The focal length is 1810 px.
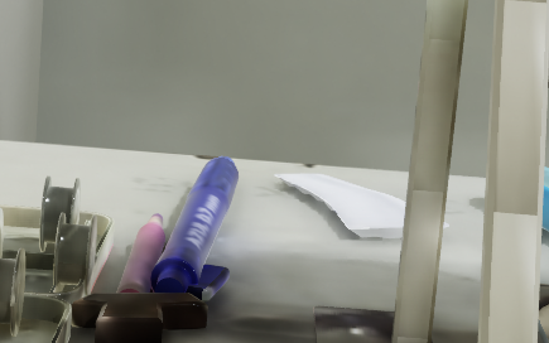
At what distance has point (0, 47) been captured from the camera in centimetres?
219.7

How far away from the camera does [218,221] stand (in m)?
0.504

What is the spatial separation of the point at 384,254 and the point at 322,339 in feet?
0.261

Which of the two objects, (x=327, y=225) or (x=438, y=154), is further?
(x=327, y=225)

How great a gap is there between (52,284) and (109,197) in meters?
0.091

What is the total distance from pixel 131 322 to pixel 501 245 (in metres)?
0.146

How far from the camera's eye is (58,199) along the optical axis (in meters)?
0.477

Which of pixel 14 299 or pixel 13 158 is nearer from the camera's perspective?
pixel 14 299

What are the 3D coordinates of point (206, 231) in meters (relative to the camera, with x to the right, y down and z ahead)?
(-0.018, 0.016, 0.485)

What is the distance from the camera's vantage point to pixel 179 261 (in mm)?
451

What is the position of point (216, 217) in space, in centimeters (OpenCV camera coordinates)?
(-1.6, 1.3, 50.2)

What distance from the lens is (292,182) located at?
0.567 metres

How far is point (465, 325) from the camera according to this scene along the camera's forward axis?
1.500 ft

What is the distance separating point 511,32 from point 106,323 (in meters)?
0.153

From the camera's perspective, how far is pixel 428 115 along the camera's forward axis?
416 mm

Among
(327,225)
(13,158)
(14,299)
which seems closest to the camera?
(14,299)

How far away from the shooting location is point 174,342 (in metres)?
0.427
